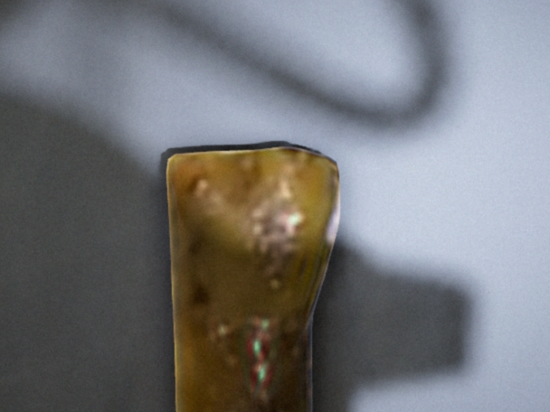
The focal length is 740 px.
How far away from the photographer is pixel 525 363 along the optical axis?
13.6cm

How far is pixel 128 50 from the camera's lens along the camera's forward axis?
0.399ft

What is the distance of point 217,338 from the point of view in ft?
0.390

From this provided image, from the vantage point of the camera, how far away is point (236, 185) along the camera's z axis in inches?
4.65

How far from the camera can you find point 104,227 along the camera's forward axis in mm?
127

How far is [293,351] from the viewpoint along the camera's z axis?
12.1 centimetres

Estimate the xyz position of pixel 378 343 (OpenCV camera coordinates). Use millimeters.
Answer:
(19, 25, 134)

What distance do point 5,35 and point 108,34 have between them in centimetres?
1.7

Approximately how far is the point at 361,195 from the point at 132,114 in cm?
4.1

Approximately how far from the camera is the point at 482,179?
0.425 feet

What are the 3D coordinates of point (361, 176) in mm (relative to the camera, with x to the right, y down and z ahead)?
(15, -5, 128)

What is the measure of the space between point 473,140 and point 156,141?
5.4 cm

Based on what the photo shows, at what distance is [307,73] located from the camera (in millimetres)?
124

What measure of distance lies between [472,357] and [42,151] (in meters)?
0.084

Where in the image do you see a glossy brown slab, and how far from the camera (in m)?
[286, 220], 0.117 m
